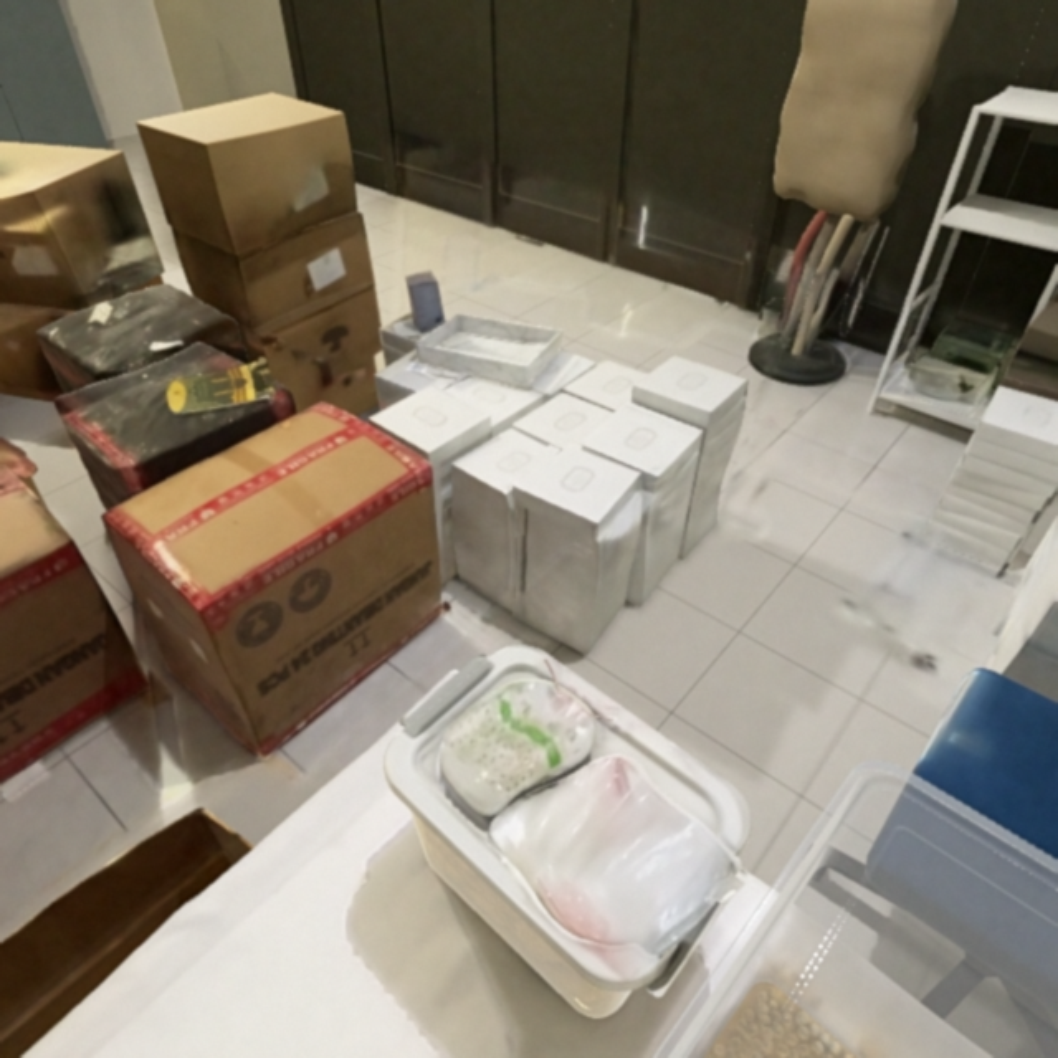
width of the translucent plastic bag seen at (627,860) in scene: 0.13 metres
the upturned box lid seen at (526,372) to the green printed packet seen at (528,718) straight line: 1.40 metres
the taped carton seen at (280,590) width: 0.65 metres
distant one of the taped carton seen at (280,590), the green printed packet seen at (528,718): the taped carton
